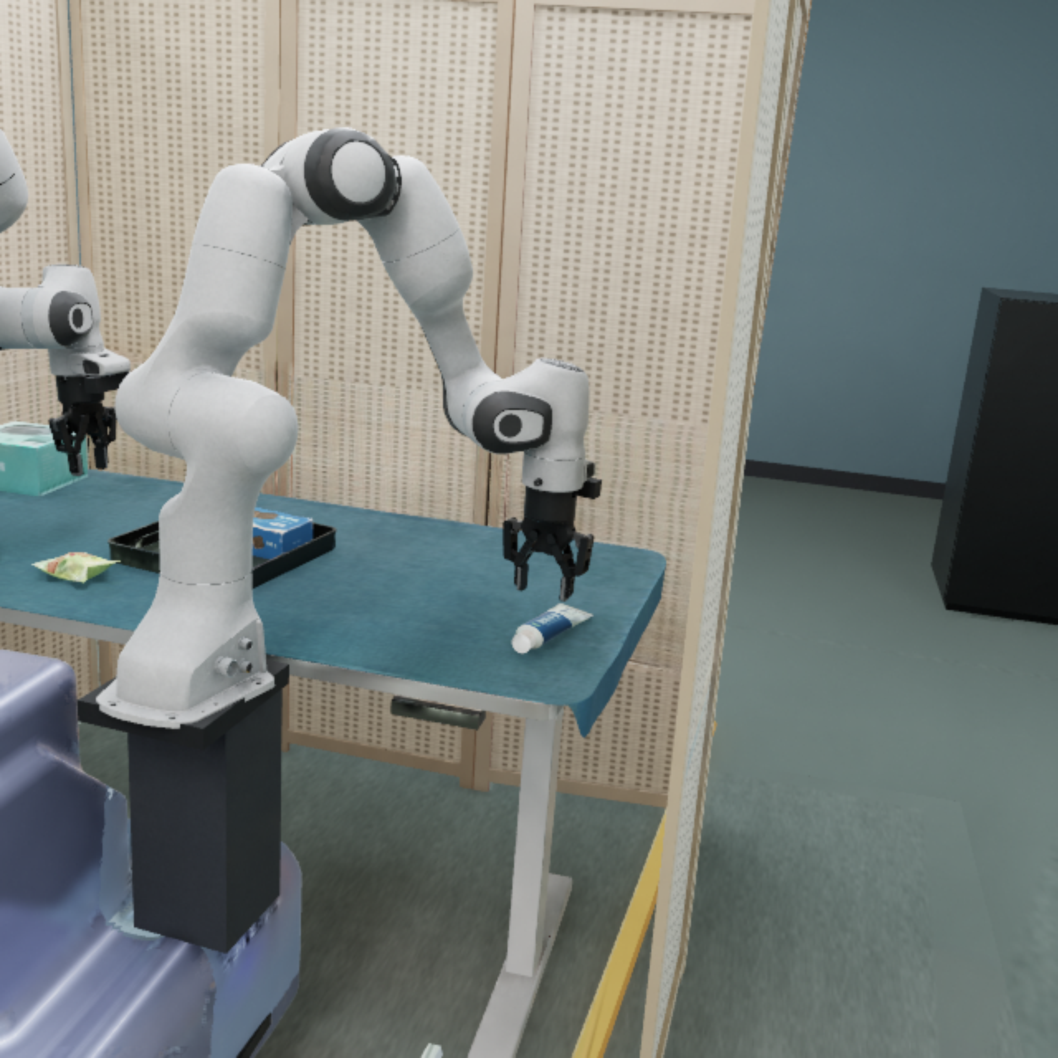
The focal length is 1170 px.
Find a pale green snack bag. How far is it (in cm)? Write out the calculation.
Location: (83, 562)
Edge pixels: (35, 567), (110, 567)
Size in pixels = 110 - 35 = 75 px
True size ~ 11.5 cm
Distance from the camera = focal length * true size / size in pixels = 1170 * 11.5 / 75 = 179.4 cm
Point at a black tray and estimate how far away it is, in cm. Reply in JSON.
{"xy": [268, 566], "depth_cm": 186.8}
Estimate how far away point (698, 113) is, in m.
2.208
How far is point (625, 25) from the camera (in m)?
2.193
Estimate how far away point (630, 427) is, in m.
2.414
